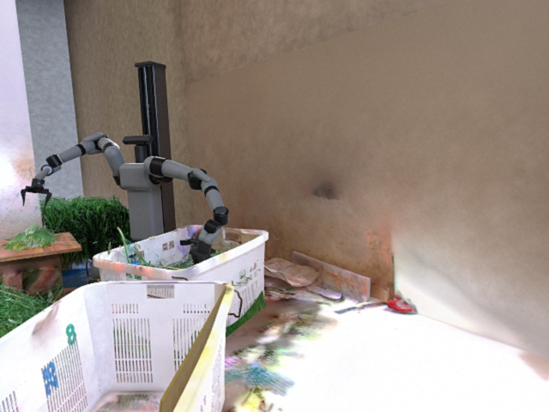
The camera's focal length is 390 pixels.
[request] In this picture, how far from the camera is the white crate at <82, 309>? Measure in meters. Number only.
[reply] 1.16
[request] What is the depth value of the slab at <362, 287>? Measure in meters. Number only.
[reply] 1.92
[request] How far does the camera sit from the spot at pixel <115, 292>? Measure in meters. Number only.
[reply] 1.22
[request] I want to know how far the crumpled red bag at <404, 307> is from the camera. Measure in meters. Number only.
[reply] 1.78
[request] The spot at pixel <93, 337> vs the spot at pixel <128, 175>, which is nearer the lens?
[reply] spot at pixel <93, 337>
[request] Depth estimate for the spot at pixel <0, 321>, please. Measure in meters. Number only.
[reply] 1.48
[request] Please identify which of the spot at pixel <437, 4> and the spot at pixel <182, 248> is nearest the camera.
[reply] spot at pixel <437, 4>
